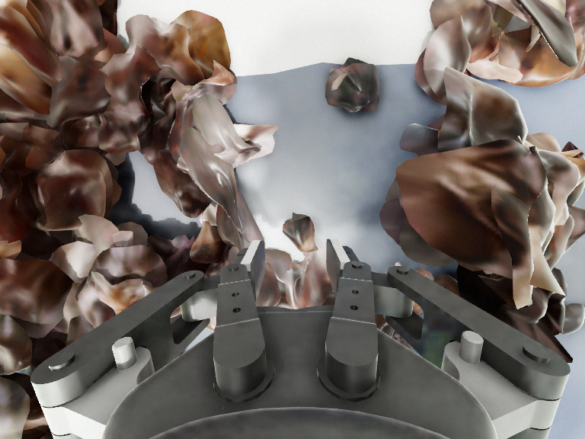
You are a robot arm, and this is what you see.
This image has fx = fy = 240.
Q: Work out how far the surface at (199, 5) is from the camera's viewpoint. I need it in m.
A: 0.183 meters
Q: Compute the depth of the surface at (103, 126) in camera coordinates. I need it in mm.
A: 174 millimeters
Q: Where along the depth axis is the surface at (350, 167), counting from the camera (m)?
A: 0.203 meters
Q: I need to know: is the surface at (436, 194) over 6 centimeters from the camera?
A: yes
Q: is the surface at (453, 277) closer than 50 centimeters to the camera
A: yes
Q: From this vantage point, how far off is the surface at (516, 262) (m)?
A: 0.093 meters
